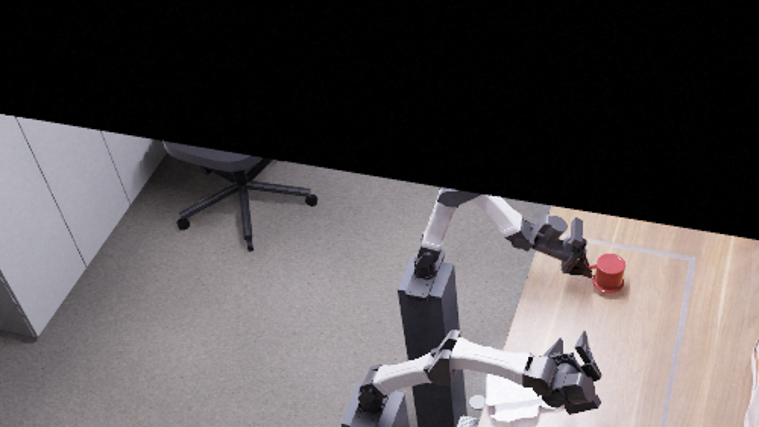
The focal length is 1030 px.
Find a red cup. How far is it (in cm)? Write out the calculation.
Pixel: (606, 283)
Edges: (607, 254), (607, 293)
Size in the image = 293 - 254 = 39 px
Real size: about 11.4 cm
Distance = focal length * real size / size in the image = 1030 * 11.4 / 39 = 301.1 cm
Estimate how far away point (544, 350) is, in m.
2.922
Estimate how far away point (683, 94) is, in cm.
116.2
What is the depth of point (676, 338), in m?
2.901
